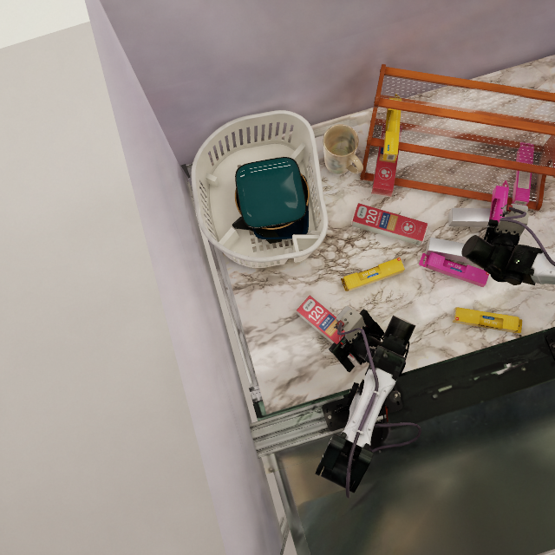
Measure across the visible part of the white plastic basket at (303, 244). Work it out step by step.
Real span ≈ 41.0 cm
Edges: (246, 116), (269, 266)
Span in the image = sqrt((269 - 246)^2 + (266 - 116)^2) = 152 px
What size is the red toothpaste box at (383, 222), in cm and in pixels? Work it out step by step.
Real span ≈ 19.8 cm
Edges: (353, 214), (425, 234)
Span in the image = sqrt((425 - 353)^2 + (234 - 214)^2) = 75 px
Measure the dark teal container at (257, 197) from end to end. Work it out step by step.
Real span ≈ 18.7 cm
Edges: (264, 159), (276, 225)
Span in the image = sqrt((276 - 264)^2 + (225 - 159)^2) = 67 px
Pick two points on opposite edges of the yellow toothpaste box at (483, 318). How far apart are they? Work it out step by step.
Real span ≈ 18.3 cm
Edges: (453, 314), (521, 325)
Span in the image = sqrt((521 - 453)^2 + (325 - 314)^2) = 69 px
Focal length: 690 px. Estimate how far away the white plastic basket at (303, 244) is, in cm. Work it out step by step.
Distance from the camera = focal length * real span / span in the image = 690 * 41.0 / 152 = 186.1 cm
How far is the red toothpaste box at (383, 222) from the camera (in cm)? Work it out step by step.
Distance from the camera = focal length * real span / span in the image = 690 * 19.8 / 75 = 182.2 cm
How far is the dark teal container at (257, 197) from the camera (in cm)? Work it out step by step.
Distance from the camera = focal length * real span / span in the image = 690 * 18.7 / 67 = 192.6 cm
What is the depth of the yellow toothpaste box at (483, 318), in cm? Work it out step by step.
Distance from the camera = focal length * real span / span in the image = 690 * 18.3 / 69 = 183.0 cm
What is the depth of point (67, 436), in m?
2.546
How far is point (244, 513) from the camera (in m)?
1.151
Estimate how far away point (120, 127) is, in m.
1.028
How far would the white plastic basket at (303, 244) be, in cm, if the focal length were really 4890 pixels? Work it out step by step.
Distance from the camera = focal length * real span / span in the image = 4890 * 41.0 / 152 = 1319.0 cm
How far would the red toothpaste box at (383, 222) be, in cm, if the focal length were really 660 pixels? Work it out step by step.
Distance from the camera = focal length * real span / span in the image = 660 * 19.8 / 75 = 174.2 cm
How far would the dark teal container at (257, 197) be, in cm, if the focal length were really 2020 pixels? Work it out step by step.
Distance from the camera = focal length * real span / span in the image = 2020 * 18.7 / 67 = 563.8 cm
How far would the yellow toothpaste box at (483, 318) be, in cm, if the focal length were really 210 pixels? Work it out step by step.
Distance from the camera = focal length * real span / span in the image = 210 * 18.3 / 69 = 55.7 cm
